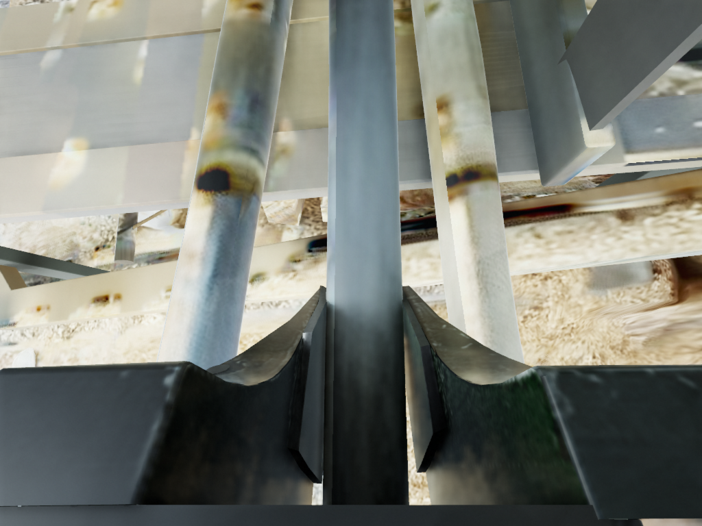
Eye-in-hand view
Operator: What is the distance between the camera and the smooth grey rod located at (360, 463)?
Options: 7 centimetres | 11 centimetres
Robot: 11 centimetres
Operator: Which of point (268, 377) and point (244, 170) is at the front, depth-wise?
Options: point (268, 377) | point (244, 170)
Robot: point (268, 377)
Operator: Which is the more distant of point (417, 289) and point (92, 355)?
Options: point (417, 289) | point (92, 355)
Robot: point (92, 355)
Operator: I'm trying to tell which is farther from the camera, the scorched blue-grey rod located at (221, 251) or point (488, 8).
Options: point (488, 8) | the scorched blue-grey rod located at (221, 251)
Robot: point (488, 8)
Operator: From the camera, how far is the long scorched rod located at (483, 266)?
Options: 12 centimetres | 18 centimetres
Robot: 18 centimetres
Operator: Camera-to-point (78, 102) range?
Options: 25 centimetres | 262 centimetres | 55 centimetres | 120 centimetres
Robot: 25 centimetres
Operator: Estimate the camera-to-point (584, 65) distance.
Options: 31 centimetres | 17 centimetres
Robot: 17 centimetres
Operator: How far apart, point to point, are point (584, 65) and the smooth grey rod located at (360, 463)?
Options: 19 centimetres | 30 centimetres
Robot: 19 centimetres
